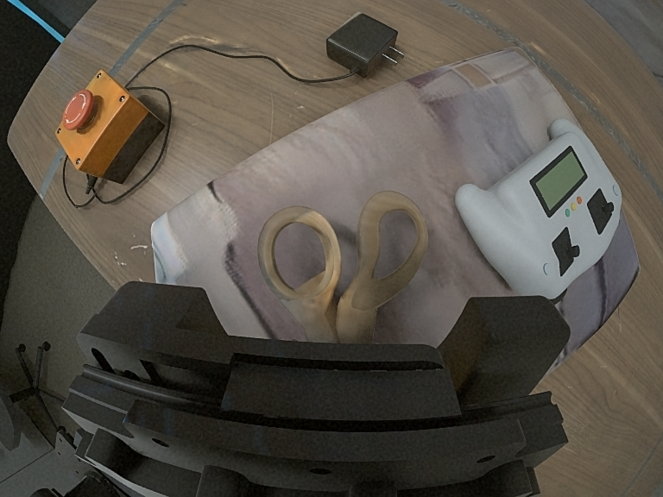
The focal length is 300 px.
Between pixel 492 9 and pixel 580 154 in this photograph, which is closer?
pixel 580 154

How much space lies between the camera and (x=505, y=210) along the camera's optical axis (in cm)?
16.3

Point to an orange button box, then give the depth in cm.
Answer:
(106, 115), 17.6 cm

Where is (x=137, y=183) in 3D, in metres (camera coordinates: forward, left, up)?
(0.234, 0.182, 0.061)

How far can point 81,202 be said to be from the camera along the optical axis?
0.793ft

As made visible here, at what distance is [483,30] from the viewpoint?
239 millimetres

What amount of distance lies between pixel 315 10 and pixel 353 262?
0.266 meters

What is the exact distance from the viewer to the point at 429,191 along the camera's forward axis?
20.2 cm

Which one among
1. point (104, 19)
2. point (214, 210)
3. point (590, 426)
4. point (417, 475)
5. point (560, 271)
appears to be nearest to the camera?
point (417, 475)

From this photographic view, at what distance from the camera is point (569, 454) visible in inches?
8.65

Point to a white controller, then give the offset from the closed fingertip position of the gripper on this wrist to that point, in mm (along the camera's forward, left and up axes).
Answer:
(547,243), offset (-4, -135, 57)

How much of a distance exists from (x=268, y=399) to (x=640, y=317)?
1.481 feet

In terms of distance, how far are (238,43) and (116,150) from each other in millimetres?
160

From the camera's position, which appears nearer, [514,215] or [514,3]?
[514,215]

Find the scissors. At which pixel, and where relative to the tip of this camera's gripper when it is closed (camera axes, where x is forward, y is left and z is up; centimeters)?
(315,298), offset (-0.8, 0.8, 2.9)

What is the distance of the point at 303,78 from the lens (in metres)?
0.240

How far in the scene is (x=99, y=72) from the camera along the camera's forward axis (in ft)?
0.587

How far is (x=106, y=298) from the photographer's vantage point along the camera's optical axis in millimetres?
1116

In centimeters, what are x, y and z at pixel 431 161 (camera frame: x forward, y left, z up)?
(20.1, -7.2, 6.3)

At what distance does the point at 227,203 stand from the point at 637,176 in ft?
1.556
